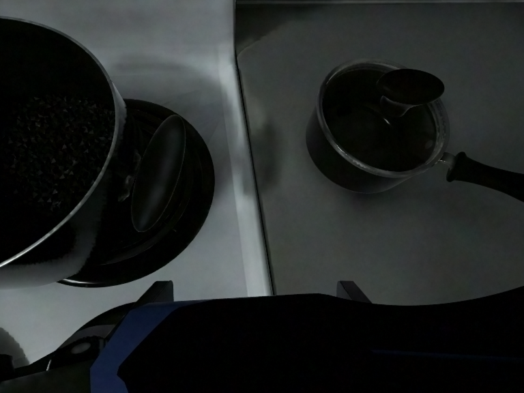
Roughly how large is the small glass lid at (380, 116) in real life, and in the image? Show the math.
True size ≈ 15.0 cm
Endpoints: (317, 96), (448, 138)
Size in the image = √((448 − 317)² + (138 − 96)²) = 138 px
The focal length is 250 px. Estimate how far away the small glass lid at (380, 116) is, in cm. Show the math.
Distance from the camera = focal length × true size / size in the image = 250 × 15.0 / 138 = 27.2 cm
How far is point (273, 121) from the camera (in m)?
0.349
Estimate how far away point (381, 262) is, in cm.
30.3
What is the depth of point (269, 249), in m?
0.294
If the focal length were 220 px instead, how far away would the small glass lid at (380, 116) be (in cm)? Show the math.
Distance from the camera = focal length × true size / size in the image = 220 × 15.0 / 138 = 23.9 cm
